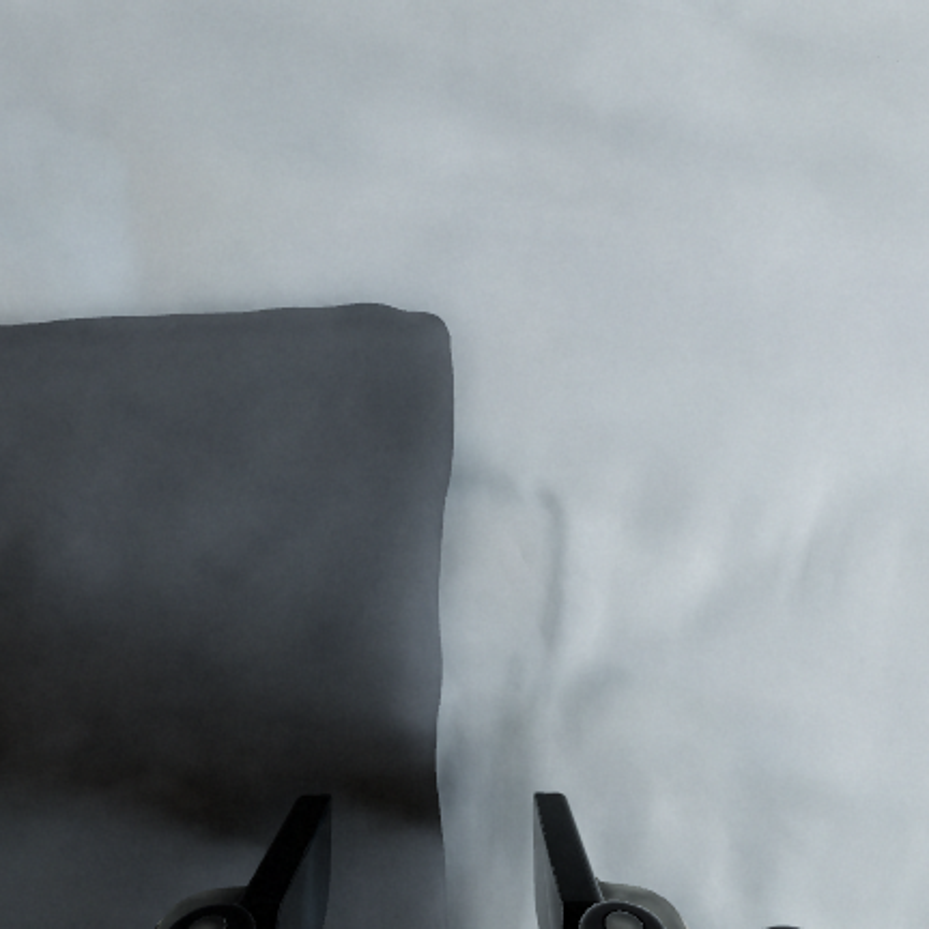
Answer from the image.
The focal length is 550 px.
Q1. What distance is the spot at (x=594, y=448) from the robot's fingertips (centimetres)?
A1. ~9.2 centimetres

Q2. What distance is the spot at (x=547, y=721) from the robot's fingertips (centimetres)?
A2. ~3.6 centimetres

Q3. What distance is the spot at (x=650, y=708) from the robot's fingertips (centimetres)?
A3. ~5.7 centimetres

